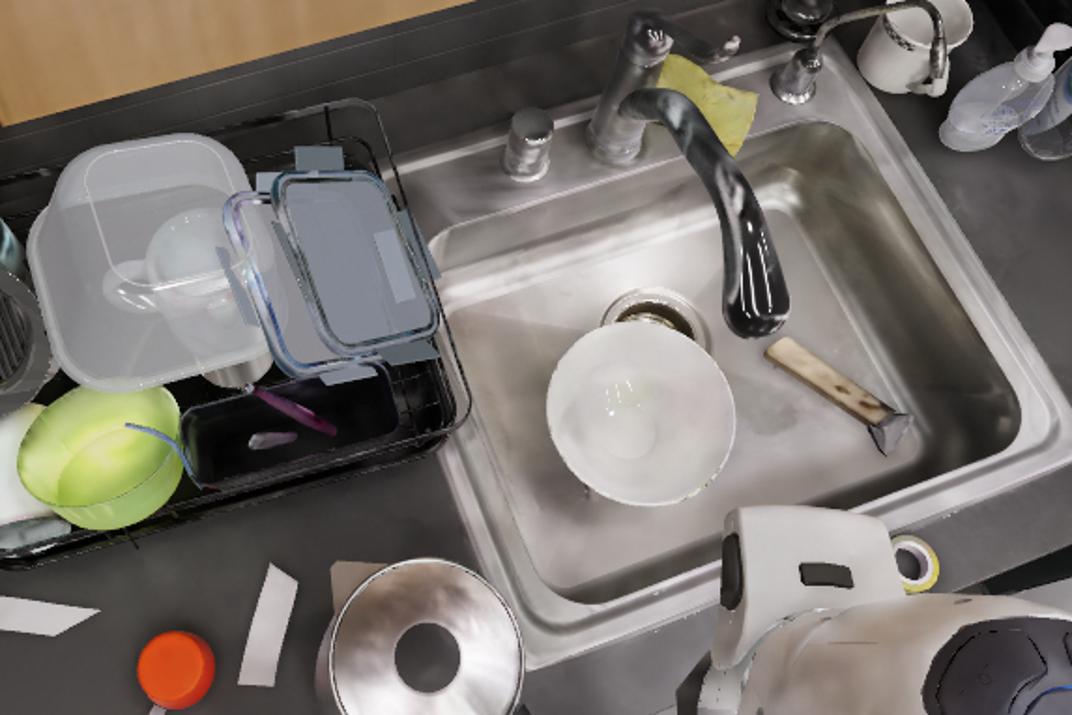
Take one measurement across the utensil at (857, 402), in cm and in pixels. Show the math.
True size ~ 15.0 cm
Edge pixels: (780, 339), (901, 437)
Size in pixels = sqrt((901 - 780)**2 + (437 - 339)**2) = 156 px
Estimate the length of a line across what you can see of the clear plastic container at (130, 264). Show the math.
True size ~ 17.4 cm
Edge pixels: (125, 140), (166, 383)
Size in pixels = sqrt((166 - 125)**2 + (383 - 140)**2) = 246 px
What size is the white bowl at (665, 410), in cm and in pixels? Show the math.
True size ~ 17.7 cm
Edge pixels: (546, 414), (735, 414)
Size in pixels = 735 - 546 = 189 px
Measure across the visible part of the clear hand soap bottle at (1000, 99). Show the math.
True size ~ 13.0 cm
Edge pixels: (941, 142), (1054, 61)
Size in pixels = sqrt((1054 - 941)**2 + (142 - 61)**2) = 139 px
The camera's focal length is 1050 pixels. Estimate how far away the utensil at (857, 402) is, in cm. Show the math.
Depth = focal length * true size / size in pixels = 1050 * 15.0 / 156 = 101.0 cm
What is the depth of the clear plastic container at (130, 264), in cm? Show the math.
Depth = focal length * true size / size in pixels = 1050 * 17.4 / 246 = 74.3 cm
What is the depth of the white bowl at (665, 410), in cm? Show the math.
Depth = focal length * true size / size in pixels = 1050 * 17.7 / 189 = 98.3 cm
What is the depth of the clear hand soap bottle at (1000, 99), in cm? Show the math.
Depth = focal length * true size / size in pixels = 1050 * 13.0 / 139 = 98.2 cm
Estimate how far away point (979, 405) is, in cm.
100.0
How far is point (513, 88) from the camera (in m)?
1.071
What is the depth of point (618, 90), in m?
0.947
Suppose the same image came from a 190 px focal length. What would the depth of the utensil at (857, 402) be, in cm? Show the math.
Depth = focal length * true size / size in pixels = 190 * 15.0 / 156 = 18.3 cm
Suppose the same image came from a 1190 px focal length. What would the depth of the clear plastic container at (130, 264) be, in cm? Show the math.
Depth = focal length * true size / size in pixels = 1190 * 17.4 / 246 = 84.2 cm
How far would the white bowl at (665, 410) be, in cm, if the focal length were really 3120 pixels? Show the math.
Depth = focal length * true size / size in pixels = 3120 * 17.7 / 189 = 292.2 cm
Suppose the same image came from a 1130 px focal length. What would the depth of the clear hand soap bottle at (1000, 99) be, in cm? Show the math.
Depth = focal length * true size / size in pixels = 1130 * 13.0 / 139 = 105.7 cm
